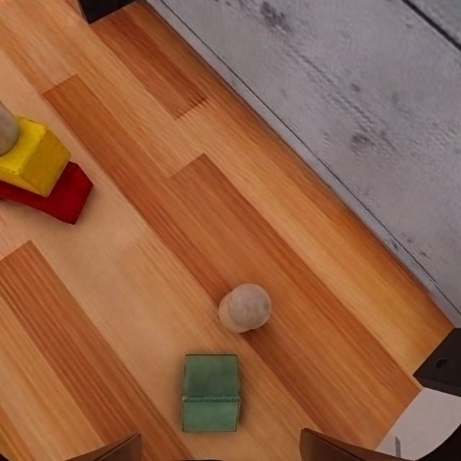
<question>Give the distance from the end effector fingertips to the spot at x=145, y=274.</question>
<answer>100 mm</answer>
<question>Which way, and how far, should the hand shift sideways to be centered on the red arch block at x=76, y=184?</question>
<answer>82 mm to the left</answer>
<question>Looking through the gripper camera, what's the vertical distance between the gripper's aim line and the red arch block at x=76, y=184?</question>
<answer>90 mm up</answer>
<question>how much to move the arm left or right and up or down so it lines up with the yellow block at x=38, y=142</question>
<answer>85 mm to the left; 116 mm up</answer>
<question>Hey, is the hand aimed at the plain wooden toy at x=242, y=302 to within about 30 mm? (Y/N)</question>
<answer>N</answer>
